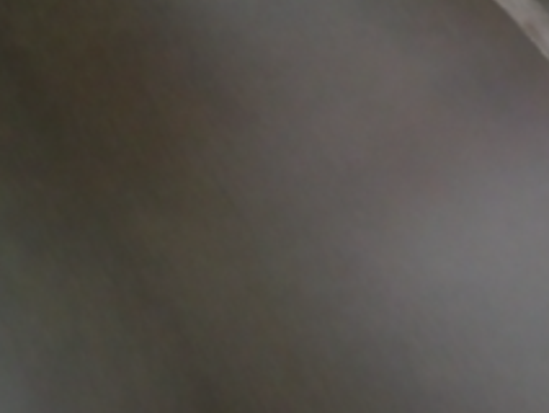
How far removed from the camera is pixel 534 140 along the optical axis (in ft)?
3.28

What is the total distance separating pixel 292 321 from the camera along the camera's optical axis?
0.76 metres

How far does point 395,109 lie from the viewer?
3.091ft

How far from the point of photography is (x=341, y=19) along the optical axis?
990mm

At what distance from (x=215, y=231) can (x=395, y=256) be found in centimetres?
17.4

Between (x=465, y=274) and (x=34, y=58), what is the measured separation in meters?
0.45

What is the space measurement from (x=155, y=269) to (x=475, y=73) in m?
0.48

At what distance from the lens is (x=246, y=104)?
867mm

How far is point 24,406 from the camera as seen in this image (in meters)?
0.64

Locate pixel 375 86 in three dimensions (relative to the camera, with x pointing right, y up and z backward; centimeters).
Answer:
(10.7, 12.8, -95.0)

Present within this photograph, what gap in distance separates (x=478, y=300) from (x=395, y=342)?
107 millimetres

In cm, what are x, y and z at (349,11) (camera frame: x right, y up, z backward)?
(8.5, 22.0, -100.2)

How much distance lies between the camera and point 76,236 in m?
0.72

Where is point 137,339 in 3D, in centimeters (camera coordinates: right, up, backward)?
(-10.5, -10.1, -69.4)

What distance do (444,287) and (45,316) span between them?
365 millimetres

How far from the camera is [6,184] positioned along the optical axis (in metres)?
0.72

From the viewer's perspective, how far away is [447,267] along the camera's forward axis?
0.85 metres
